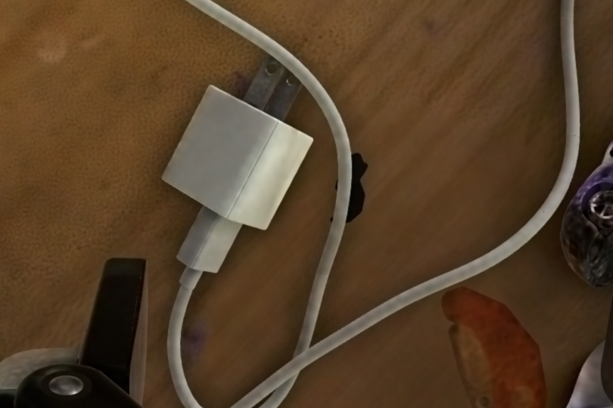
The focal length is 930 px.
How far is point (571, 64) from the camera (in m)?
0.267
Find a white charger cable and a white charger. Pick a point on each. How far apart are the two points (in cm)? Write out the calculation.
White charger cable: at (242, 27), depth ~ 23.5 cm
White charger: at (241, 144), depth ~ 23.8 cm
Difference across the image ~ 3.0 cm
Depth difference = 23.8 - 23.5 = 0.3 cm
Total distance = sqrt(difference across the image**2 + depth difference**2) = sqrt(3.0**2 + 0.3**2) = 3.0 cm
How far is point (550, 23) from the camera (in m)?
0.273
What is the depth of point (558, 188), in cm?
24.9
